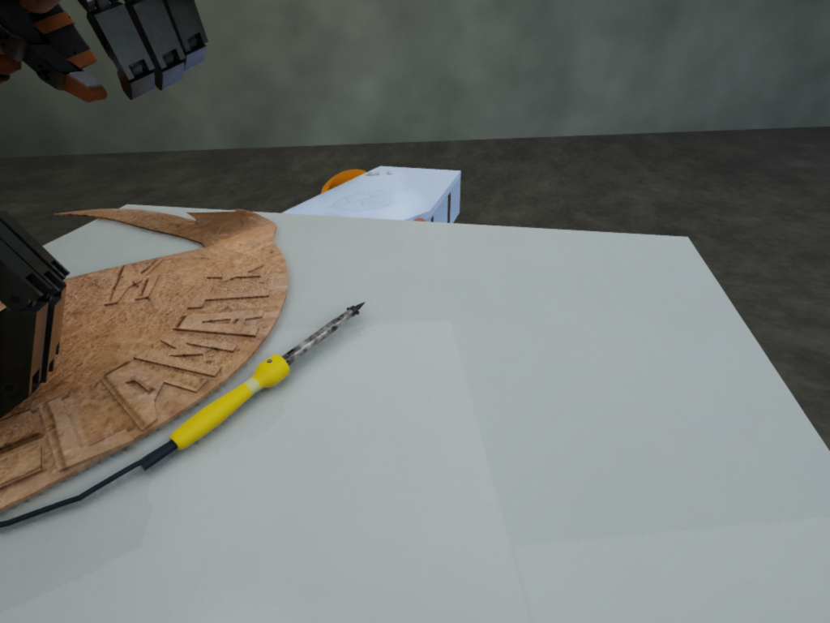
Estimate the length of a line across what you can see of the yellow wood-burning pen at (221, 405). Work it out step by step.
Real span: about 23.2 cm
Edges: (140, 464), (359, 308)
Span in pixels = sqrt((359 - 140)^2 + (464 - 308)^2) = 269 px
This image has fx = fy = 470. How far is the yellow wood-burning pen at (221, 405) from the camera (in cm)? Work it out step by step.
Depth = focal length * real span / span in pixels = 470 * 23.2 / 269 = 40.5 cm
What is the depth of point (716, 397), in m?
0.392
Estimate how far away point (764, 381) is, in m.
0.408
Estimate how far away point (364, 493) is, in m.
0.320
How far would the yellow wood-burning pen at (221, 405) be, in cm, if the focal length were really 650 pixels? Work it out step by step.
Depth = focal length * real span / span in pixels = 650 * 23.2 / 269 = 56.1 cm
